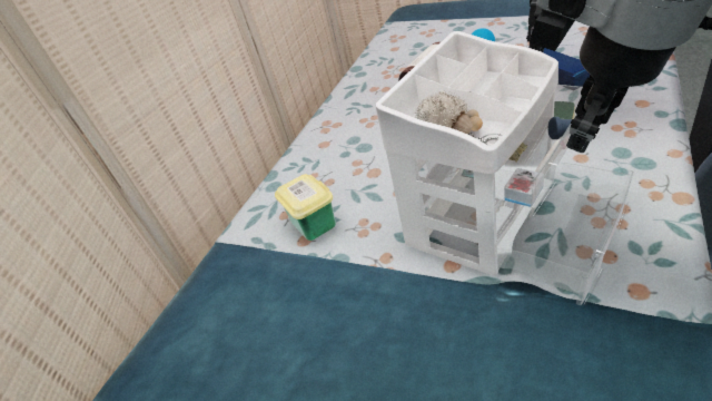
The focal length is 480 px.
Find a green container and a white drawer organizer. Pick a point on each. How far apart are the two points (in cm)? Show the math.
Green container: pixel (317, 219), depth ~ 76.1 cm
White drawer organizer: pixel (446, 177), depth ~ 60.1 cm
Difference in the image plane ~ 18.6 cm
Depth difference = 76.1 - 60.1 = 16.0 cm
Total distance = sqrt(difference in the image plane**2 + depth difference**2) = sqrt(18.6**2 + 16.0**2) = 24.5 cm
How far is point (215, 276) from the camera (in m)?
0.771
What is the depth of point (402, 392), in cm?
55.8
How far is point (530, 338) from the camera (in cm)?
57.6
